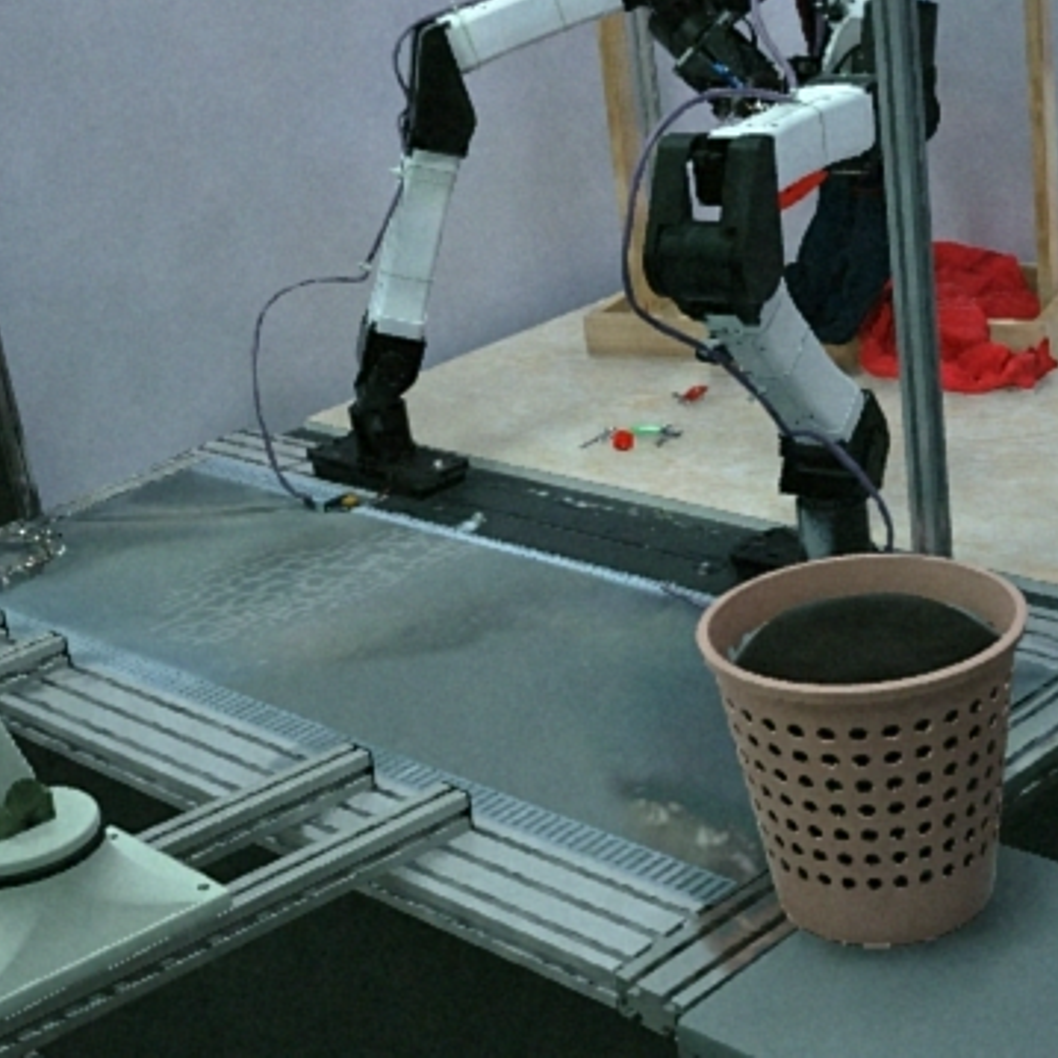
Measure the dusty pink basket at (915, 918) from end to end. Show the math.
True size ≈ 25.4 cm
Opposite edges: (862, 554), (862, 945)
Size in pixels = 945 - 554 = 391 px
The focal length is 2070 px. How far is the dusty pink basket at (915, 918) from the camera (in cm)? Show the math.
Depth = focal length * true size / size in pixels = 2070 * 25.4 / 391 = 134.5 cm
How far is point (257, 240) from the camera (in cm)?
244.9
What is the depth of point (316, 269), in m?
2.52
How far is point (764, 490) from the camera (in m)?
2.04
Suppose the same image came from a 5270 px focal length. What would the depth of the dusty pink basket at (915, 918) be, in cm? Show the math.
Depth = focal length * true size / size in pixels = 5270 * 25.4 / 391 = 342.3 cm
